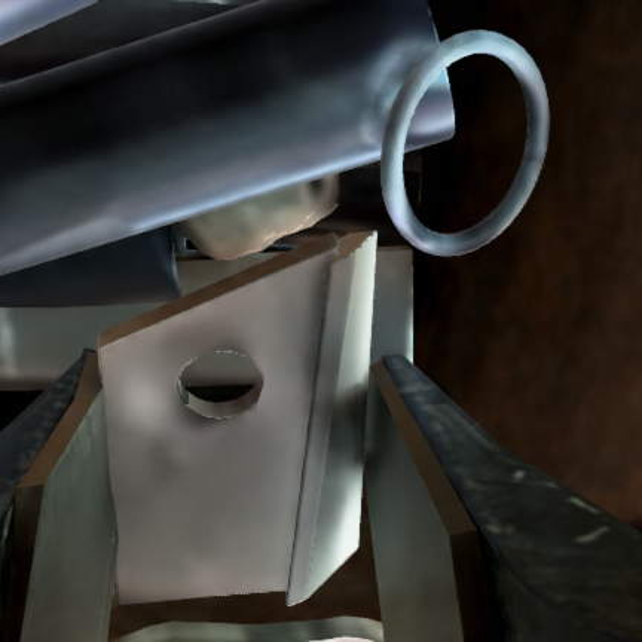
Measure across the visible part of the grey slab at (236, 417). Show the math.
Real size ≈ 3.2 cm
Endpoints: (105, 416), (365, 418)
Apparent size = √((365 − 105)² + (418 − 416)²) = 260 px
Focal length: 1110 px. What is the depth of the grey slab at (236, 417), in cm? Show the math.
Depth = focal length × real size / apparent size = 1110 × 3.2 / 260 = 13.7 cm
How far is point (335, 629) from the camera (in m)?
0.196
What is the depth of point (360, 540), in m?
0.261
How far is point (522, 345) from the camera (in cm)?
25.3
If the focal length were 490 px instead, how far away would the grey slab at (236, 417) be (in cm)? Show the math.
Depth = focal length × real size / apparent size = 490 × 3.2 / 260 = 6.0 cm
